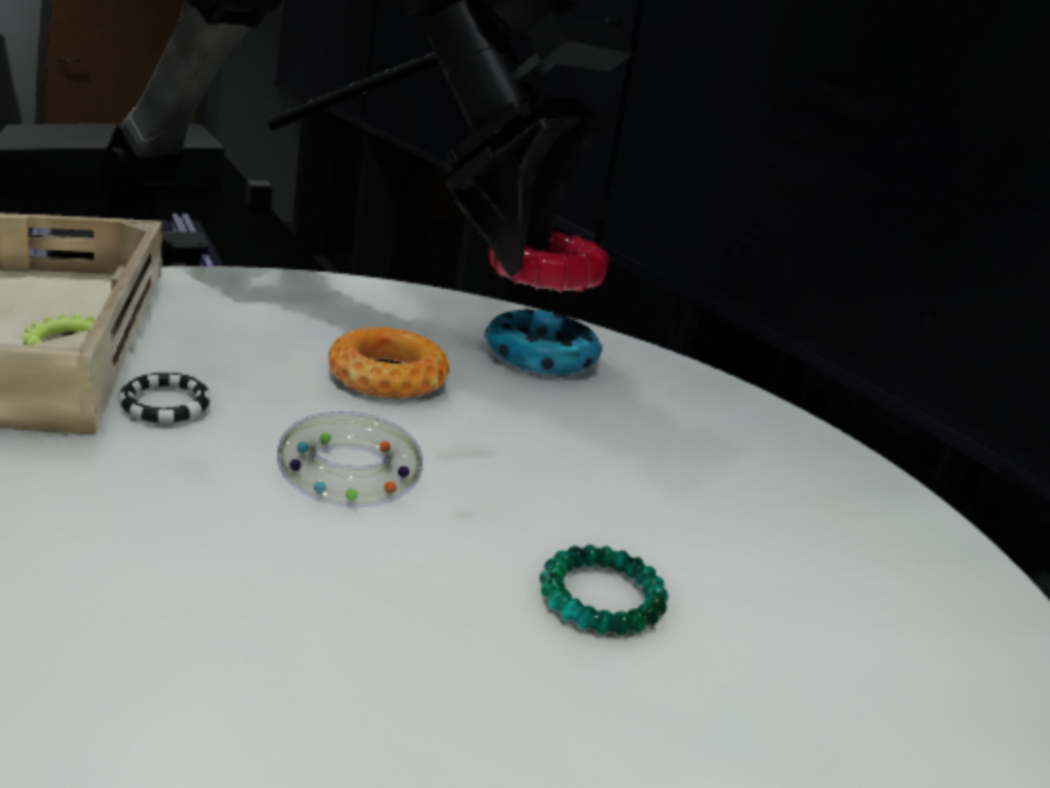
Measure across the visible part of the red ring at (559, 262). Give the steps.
Actual size ≈ 9.2 cm
Edge pixels: (489, 262), (607, 262)
Apparent size = 607 − 489 = 118 px
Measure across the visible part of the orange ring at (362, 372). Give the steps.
Actual size ≈ 8.6 cm
Edge pixels: (328, 362), (449, 362)
Apparent size = 449 − 328 = 121 px
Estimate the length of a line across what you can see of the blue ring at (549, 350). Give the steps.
Actual size ≈ 9.6 cm
Edge pixels: (484, 332), (600, 353)
Apparent size = √((600 − 484)² + (353 − 332)²) = 118 px
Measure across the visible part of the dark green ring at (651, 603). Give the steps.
Actual size ≈ 6.3 cm
Edge pixels: (543, 571), (667, 609)
Apparent size = √((667 − 543)² + (609 − 571)²) = 130 px
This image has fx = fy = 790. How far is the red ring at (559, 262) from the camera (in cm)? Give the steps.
Distance = focal length × actual size / apparent size = 790 × 9.2 / 118 = 61.6 cm
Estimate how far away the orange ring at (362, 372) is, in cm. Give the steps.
Distance = focal length × actual size / apparent size = 790 × 8.6 / 121 = 56.1 cm
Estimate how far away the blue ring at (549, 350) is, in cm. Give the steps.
Distance = focal length × actual size / apparent size = 790 × 9.6 / 118 = 64.3 cm
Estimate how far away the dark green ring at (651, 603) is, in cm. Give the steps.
Distance = focal length × actual size / apparent size = 790 × 6.3 / 130 = 38.3 cm
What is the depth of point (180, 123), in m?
0.807
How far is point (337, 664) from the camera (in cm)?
30.5
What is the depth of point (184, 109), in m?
0.792
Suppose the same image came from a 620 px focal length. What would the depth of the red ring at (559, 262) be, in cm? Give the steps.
Distance = focal length × actual size / apparent size = 620 × 9.2 / 118 = 48.3 cm
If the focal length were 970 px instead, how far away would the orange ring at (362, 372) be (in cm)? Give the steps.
Distance = focal length × actual size / apparent size = 970 × 8.6 / 121 = 68.9 cm
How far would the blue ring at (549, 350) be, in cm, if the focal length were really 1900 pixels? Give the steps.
Distance = focal length × actual size / apparent size = 1900 × 9.6 / 118 = 154.6 cm
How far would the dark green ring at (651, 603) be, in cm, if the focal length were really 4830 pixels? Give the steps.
Distance = focal length × actual size / apparent size = 4830 × 6.3 / 130 = 234.1 cm
